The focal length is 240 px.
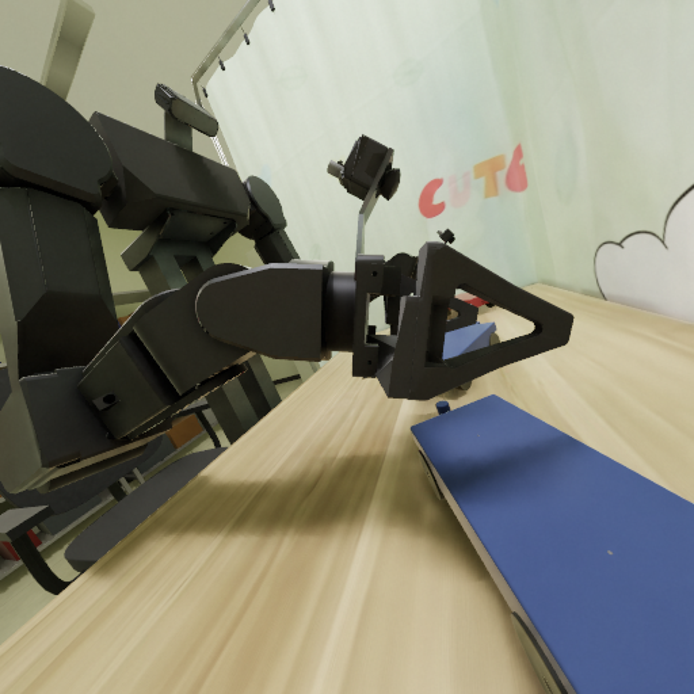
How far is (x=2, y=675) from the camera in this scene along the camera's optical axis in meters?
0.171

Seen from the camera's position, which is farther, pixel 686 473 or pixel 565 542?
pixel 686 473

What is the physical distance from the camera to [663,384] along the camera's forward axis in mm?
192

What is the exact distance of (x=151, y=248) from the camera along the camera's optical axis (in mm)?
460

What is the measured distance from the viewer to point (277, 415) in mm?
460

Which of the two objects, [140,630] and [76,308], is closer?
[140,630]

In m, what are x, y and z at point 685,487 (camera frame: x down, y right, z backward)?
(0.074, 0.178, -0.126)

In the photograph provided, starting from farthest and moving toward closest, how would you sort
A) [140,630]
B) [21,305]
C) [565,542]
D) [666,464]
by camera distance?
[21,305]
[140,630]
[666,464]
[565,542]

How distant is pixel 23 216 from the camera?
264mm

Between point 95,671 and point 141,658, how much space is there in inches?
1.32

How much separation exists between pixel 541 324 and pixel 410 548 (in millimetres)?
149

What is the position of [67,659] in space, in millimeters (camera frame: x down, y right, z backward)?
(214, -192, -164)

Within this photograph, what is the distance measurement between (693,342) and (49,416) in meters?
0.578

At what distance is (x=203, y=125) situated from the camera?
0.439 metres

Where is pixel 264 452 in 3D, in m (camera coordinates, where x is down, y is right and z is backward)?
(0.149, -0.116, -0.339)

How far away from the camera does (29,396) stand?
0.196 metres

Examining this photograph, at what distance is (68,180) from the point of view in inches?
11.38

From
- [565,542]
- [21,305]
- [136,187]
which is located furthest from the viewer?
[136,187]

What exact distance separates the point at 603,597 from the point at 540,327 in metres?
0.094

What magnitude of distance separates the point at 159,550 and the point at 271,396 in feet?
1.380

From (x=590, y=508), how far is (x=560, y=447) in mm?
35

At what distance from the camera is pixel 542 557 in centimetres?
8.6
